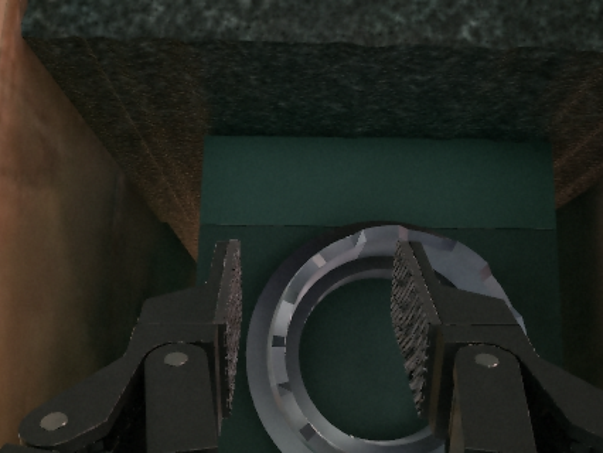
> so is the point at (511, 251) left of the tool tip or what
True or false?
False.
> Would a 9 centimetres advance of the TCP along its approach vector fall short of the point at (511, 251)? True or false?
True.
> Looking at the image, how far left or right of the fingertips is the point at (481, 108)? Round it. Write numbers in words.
Right: eight centimetres.
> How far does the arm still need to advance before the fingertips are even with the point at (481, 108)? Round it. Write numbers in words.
Sixteen centimetres.
